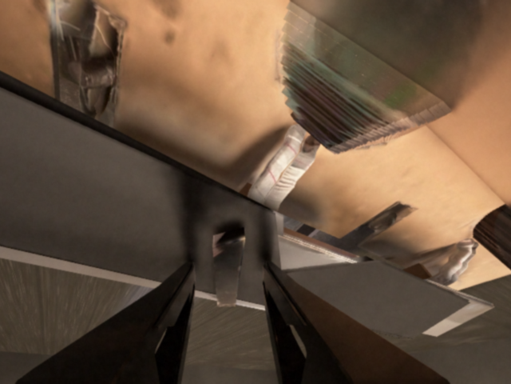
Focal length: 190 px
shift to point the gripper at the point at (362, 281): Right 9 cm, down 2 cm.
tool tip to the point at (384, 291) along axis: 2 cm.
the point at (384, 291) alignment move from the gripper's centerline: Right 12 cm, down 3 cm.
